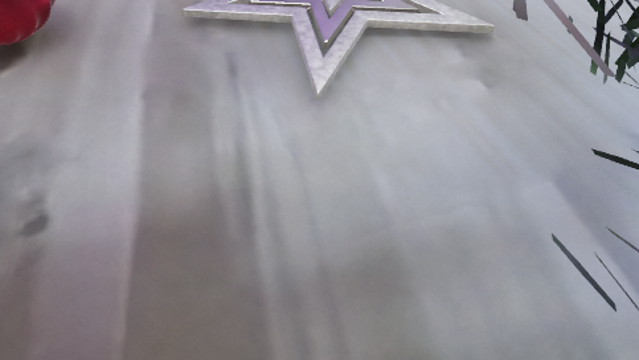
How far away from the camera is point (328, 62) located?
21.2 cm

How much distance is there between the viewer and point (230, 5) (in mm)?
238

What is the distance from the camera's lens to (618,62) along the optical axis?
2.81 inches

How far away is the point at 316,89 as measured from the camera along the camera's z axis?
0.662ft

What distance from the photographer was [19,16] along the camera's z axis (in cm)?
20.4

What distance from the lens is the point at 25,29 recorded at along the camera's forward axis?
0.21 m

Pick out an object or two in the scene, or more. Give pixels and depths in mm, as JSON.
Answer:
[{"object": "star tree topper", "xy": [373, 13], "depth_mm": 235}]

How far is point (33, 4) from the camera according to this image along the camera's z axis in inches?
8.16

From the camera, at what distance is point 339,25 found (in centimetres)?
23.1
